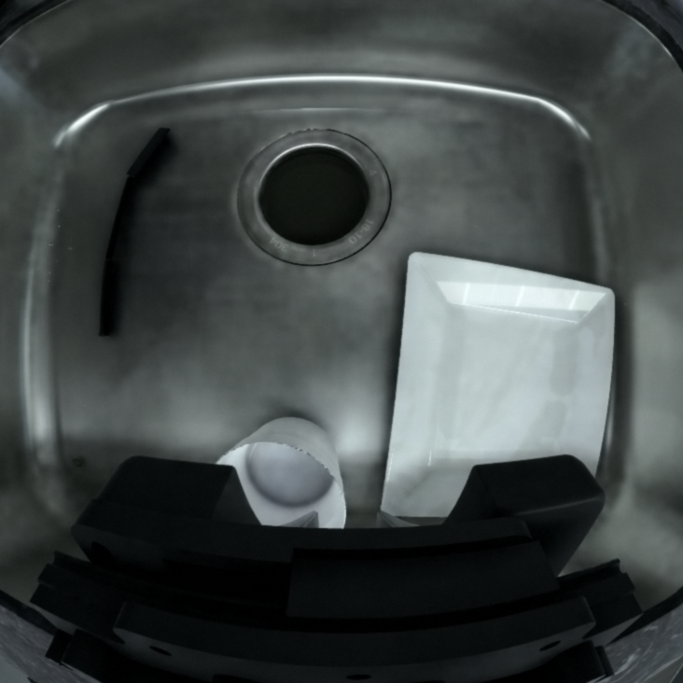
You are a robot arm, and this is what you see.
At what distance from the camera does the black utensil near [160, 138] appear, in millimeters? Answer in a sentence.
Along the camera's viewing axis, the black utensil near [160, 138] is 233 mm out.
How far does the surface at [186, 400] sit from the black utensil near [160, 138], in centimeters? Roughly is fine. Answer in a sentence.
The actual distance between the black utensil near [160, 138] and the surface at [186, 400] is close to 22 cm.
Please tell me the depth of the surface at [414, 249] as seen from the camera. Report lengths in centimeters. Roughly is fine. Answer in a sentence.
Measured from the camera, the surface at [414, 249] is 25 cm away.
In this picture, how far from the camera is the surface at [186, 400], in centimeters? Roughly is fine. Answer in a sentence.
The distance from the camera to the surface at [186, 400] is 24 cm.
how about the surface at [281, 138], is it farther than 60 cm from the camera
Nope
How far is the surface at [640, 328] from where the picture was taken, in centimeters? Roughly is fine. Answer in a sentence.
The distance between the lens and the surface at [640, 328] is 21 cm.
